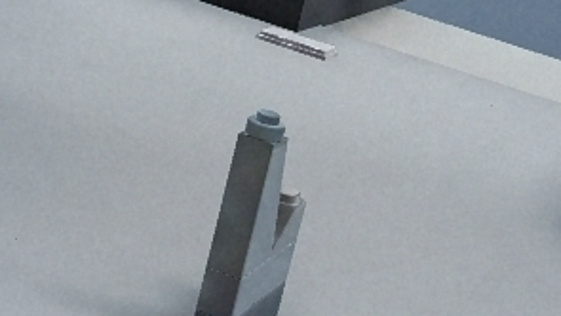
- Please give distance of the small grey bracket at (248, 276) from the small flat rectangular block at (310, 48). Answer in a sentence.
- I get 29.2 centimeters.
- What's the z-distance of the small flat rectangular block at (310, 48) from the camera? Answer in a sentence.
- I'd estimate 57.2 centimeters.
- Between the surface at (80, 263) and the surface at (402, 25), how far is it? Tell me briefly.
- Roughly 40.5 centimeters in a straight line.
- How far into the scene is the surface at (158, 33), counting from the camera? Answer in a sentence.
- That's 54.6 centimeters.
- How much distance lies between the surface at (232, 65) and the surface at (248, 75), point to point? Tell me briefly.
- Around 1.1 centimeters, point to point.
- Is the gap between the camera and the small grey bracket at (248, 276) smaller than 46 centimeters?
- yes
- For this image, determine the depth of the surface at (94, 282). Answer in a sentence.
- It's about 31.1 centimeters away.
